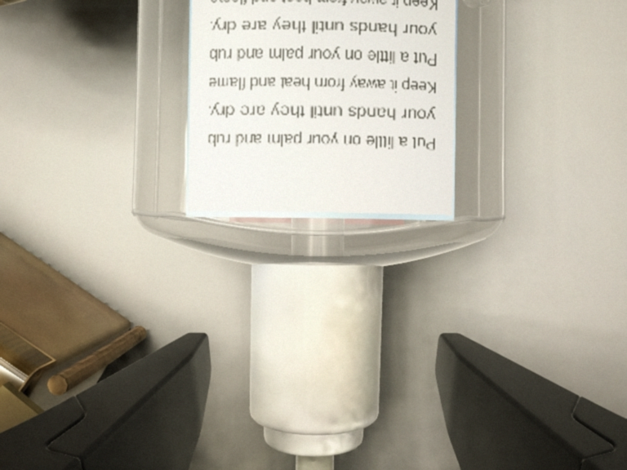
- Is the spot at (x=110, y=19) left or right of the gripper, and by how much? Tell me briefly.
- From here, 54 millimeters left.
- Is the spot at (x=466, y=252) left or right of the gripper, and by how much? Tell me briefly.
- From here, 36 millimeters right.
- Is the spot at (x=522, y=292) left or right of the gripper, and by how much? Tell me briefly.
- From here, 50 millimeters right.
- What advance is still needed to bring the fingertips level with the spot at (x=522, y=292)? Tell me briefly.
- 27 millimeters more.
- In the gripper's frame of reference, is the spot at (x=110, y=19) up or down from the jaws' axis, and how much? Tell me briefly.
- A correction of 57 millimeters up.
